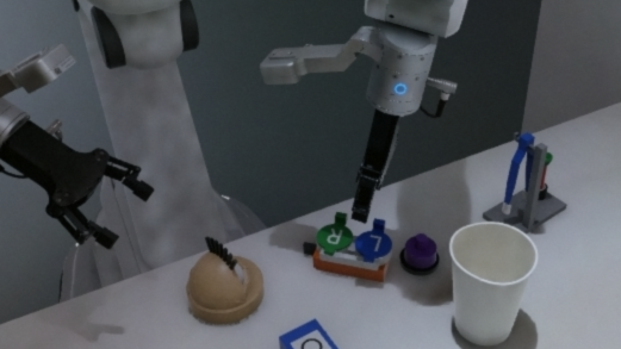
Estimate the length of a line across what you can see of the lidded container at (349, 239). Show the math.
Physical size ≈ 9.2 cm
Edge pixels: (317, 234), (392, 247)
Size in the image = √((392 − 317)² + (247 − 234)²) = 76 px
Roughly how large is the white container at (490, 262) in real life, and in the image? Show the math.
Physical size ≈ 13.0 cm
Edge pixels: (491, 221), (500, 342)
Size in the image = √((500 − 491)² + (342 − 221)²) = 121 px
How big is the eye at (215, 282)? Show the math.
Physical size ≈ 8.7 cm
Edge pixels: (190, 271), (260, 303)
Size in the image = √((260 − 190)² + (303 − 271)²) = 77 px
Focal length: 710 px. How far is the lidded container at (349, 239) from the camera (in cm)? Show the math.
Depth = focal length × physical size / size in the image = 710 × 9.2 / 76 = 85.9 cm
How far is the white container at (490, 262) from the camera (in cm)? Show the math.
Depth = focal length × physical size / size in the image = 710 × 13.0 / 121 = 76.3 cm
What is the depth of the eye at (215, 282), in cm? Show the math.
Depth = focal length × physical size / size in the image = 710 × 8.7 / 77 = 80.2 cm
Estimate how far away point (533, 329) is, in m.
0.781
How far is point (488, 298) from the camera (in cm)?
70.9
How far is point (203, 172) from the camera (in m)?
1.494
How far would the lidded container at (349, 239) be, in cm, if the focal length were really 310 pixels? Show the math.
Depth = focal length × physical size / size in the image = 310 × 9.2 / 76 = 37.5 cm
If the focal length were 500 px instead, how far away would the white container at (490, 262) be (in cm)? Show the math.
Depth = focal length × physical size / size in the image = 500 × 13.0 / 121 = 53.7 cm
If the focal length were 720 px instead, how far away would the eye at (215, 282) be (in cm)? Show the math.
Depth = focal length × physical size / size in the image = 720 × 8.7 / 77 = 81.4 cm
